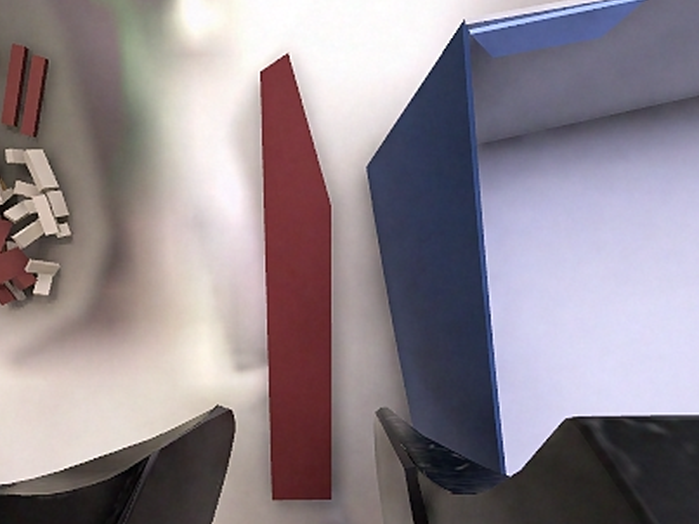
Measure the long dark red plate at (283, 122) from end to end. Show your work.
Actual span ≈ 18.4 cm
Opposite edges: (293, 73), (305, 499)
Span in the image = √((305 - 293)² + (499 - 73)²) = 426 px
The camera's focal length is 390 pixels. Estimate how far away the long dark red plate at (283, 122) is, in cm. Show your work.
Depth = focal length · actual span / span in the image = 390 · 18.4 / 426 = 16.8 cm
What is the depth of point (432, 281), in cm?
12.7
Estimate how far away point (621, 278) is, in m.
0.17
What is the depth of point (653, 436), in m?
0.02
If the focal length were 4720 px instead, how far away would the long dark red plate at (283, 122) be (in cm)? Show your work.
Depth = focal length · actual span / span in the image = 4720 · 18.4 / 426 = 203.9 cm
